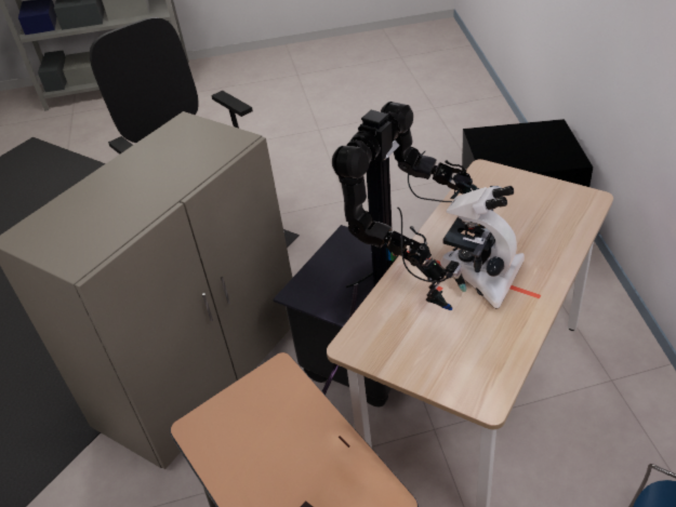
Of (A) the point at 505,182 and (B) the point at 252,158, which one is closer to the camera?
(B) the point at 252,158

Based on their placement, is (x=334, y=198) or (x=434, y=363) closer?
(x=434, y=363)

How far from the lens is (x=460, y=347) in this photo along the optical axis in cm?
220.8

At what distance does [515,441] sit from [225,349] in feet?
4.001

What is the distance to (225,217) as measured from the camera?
2624mm

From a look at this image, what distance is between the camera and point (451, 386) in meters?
2.102

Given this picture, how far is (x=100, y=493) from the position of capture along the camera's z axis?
111.26 inches

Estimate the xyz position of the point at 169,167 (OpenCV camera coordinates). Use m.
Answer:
(-0.601, -0.312, 2.575)

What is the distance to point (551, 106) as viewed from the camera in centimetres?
392.1

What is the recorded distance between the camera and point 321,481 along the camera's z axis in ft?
6.249

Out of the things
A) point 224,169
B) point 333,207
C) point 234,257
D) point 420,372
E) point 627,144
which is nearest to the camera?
point 420,372

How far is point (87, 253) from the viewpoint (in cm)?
225.6

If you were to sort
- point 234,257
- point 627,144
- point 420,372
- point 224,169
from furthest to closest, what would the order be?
point 627,144, point 234,257, point 224,169, point 420,372

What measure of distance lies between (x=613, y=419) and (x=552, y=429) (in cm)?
25.9

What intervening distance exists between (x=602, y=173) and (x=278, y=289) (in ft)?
5.511

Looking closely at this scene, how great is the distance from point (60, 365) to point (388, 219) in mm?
1339

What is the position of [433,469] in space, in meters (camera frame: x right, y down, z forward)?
(0.371, 0.838, 2.735)

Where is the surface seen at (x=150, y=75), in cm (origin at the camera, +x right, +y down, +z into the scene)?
(-91.6, -88.0, 352.6)

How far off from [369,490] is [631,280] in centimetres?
196.8

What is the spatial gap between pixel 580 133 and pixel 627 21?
786mm

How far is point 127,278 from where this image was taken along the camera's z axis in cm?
230.4

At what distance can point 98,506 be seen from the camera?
2785 mm
